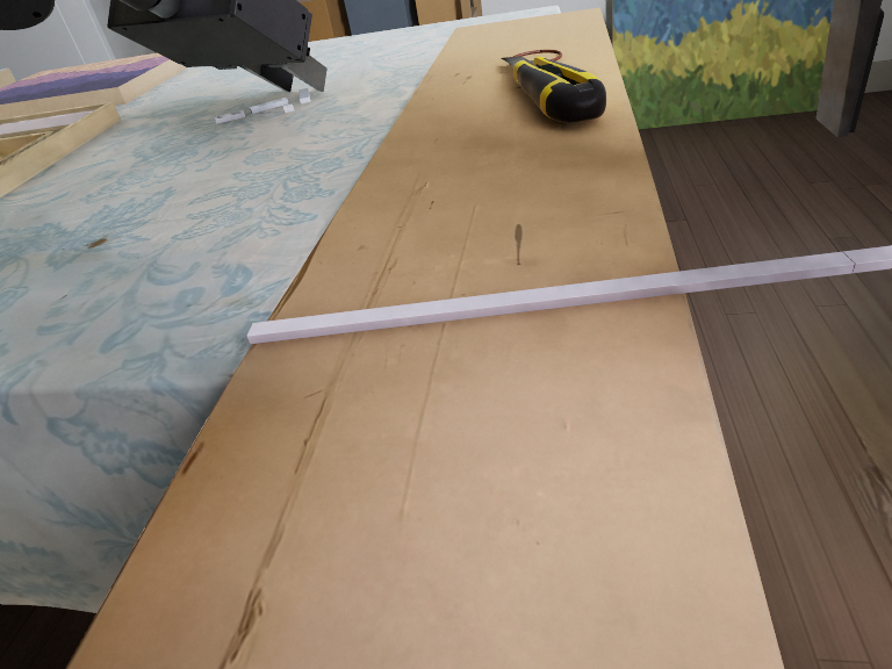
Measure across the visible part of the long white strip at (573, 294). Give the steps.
Physical size ≈ 26.1 cm
Edge pixels: (248, 333), (852, 261)
Apparent size = √((852 - 248)² + (333 - 261)²) = 608 px
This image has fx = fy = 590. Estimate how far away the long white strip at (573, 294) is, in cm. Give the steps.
Distance from the camera = focal length × physical size / apparent size = 590 × 26.1 / 608 = 25.3 cm
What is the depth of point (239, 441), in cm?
22.4
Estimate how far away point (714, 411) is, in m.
0.199
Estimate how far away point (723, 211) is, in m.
1.849
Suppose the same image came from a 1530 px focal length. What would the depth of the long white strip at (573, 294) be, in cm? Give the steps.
Distance from the camera = focal length × physical size / apparent size = 1530 × 26.1 / 608 = 65.7 cm
